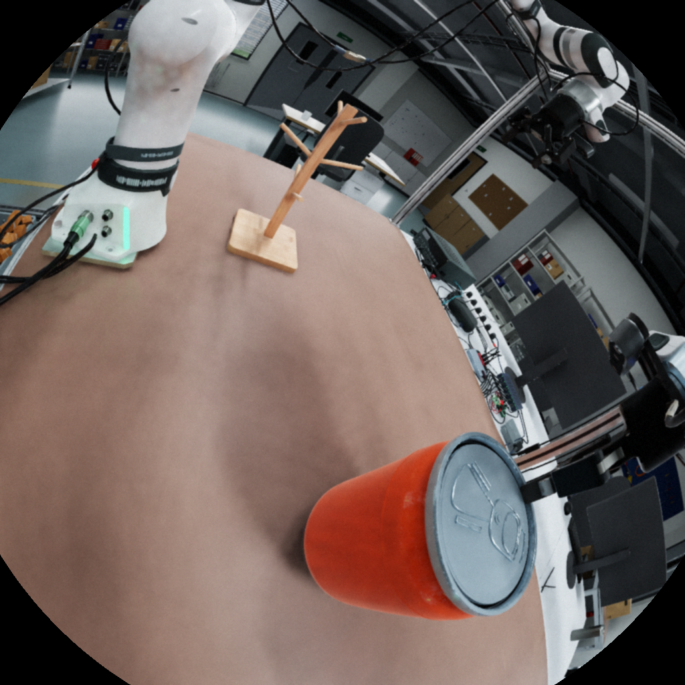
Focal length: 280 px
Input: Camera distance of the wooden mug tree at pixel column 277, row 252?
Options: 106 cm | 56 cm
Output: 56 cm
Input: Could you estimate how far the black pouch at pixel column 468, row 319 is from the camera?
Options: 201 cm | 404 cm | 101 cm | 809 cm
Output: 101 cm
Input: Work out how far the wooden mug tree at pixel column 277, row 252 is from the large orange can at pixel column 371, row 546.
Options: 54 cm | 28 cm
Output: 54 cm
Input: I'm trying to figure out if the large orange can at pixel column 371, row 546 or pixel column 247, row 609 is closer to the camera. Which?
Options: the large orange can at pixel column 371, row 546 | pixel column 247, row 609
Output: the large orange can at pixel column 371, row 546
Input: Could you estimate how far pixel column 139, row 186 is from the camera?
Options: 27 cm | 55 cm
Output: 27 cm
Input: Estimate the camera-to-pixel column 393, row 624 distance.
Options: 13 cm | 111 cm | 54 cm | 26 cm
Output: 26 cm
